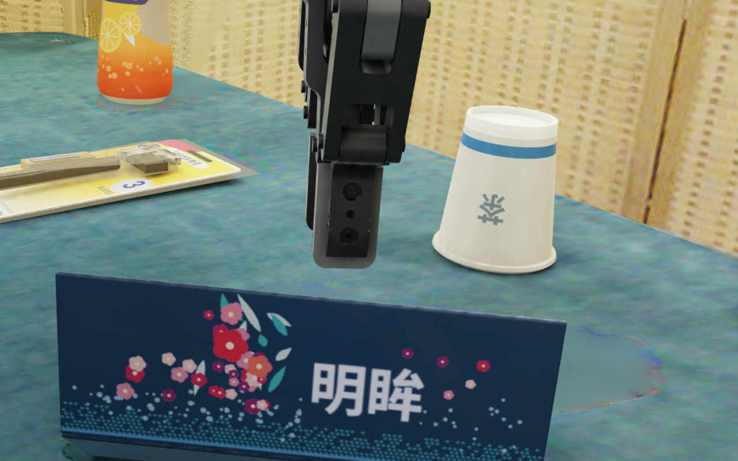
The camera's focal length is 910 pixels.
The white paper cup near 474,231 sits 51.2 centimetres from the camera.
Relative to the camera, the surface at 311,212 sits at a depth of 34.8 centimetres.
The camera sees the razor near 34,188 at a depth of 57.2 centimetres.
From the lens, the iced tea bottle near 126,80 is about 80.8 centimetres away.
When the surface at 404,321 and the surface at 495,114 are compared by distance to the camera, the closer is the surface at 404,321.
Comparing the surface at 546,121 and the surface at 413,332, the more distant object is the surface at 546,121.
